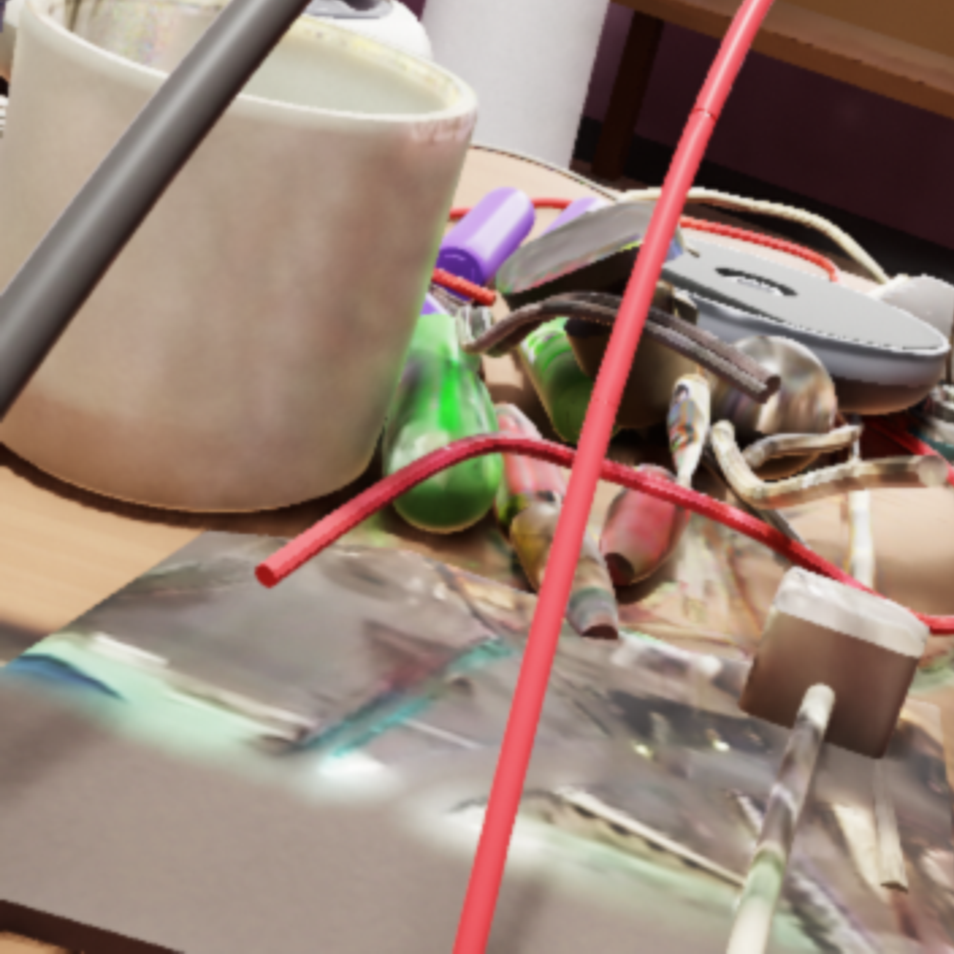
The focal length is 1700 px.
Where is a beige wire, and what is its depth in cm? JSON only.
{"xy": [833, 475], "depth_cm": 27.2}
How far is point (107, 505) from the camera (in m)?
0.288
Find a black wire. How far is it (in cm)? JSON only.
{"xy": [771, 378], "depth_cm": 25.1}
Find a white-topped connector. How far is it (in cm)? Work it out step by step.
Pixel: (830, 624)
Endpoints: (762, 636), (907, 689)
Span in pixels = √((907 − 762)² + (689 − 636)²) = 154 px
Physical span ≈ 2.4 cm
Depth = focal length × physical span / span in pixels = 1700 × 2.4 / 154 = 26.5 cm
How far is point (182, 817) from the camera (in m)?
0.210
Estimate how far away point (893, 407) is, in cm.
40.2
